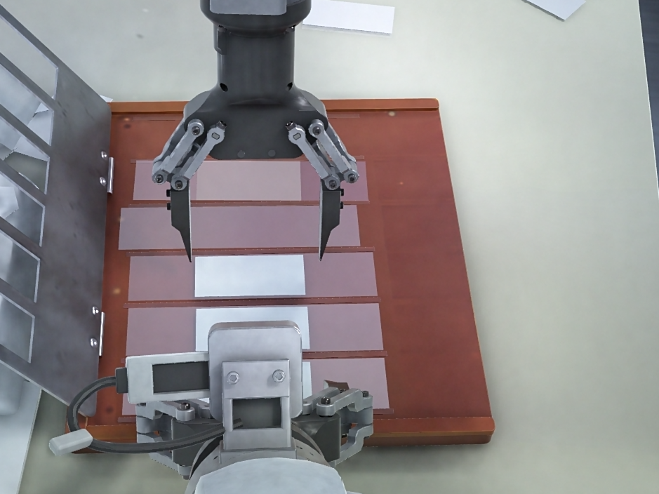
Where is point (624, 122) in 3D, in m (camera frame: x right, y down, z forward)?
(0.240, -0.101, 1.005)

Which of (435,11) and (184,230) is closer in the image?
(184,230)

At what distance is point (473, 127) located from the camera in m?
0.993

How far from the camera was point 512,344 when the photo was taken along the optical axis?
858 millimetres

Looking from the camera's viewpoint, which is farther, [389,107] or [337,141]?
[389,107]

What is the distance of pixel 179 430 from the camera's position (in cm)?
67.3

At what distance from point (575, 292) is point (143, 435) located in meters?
0.343

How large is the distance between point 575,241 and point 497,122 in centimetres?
13.2

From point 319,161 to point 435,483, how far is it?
219mm

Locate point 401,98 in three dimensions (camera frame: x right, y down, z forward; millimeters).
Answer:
(58, -118, 987)

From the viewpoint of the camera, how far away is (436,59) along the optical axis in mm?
1043

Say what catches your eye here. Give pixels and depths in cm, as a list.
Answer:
- translucent film (144, 277): 86.2 cm
- white strip (207, 282): 86.0 cm
- slotted board (74, 269): 82.5 cm

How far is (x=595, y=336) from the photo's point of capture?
0.866 metres

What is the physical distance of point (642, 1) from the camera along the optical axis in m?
2.282

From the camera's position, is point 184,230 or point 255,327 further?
point 184,230

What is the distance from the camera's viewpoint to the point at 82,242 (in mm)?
847

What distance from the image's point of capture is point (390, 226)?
905mm

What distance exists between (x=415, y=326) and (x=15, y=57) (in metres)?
0.418
